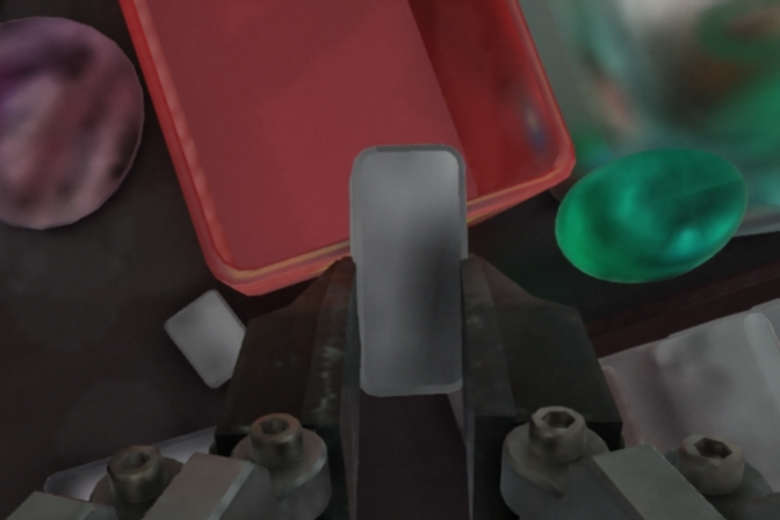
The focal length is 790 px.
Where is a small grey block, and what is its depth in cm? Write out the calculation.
Position in the image: (206, 336)
Opposite edges: (186, 358), (238, 319)
Apparent span = √((238 - 186)² + (358 - 319)²) = 65 px
True span ≈ 1.7 cm
Distance = focal length × true span / apparent span = 790 × 1.7 / 65 = 20.7 cm
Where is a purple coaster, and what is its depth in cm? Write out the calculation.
Position in the image: (57, 103)
Opposite edges: (18, 19), (58, 226)
Apparent span = √((58 - 18)² + (226 - 19)²) = 211 px
True span ≈ 6.2 cm
Distance = focal length × true span / apparent span = 790 × 6.2 / 211 = 23.2 cm
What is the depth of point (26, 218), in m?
0.218
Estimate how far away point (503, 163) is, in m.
0.207
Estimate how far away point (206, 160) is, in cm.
22.3
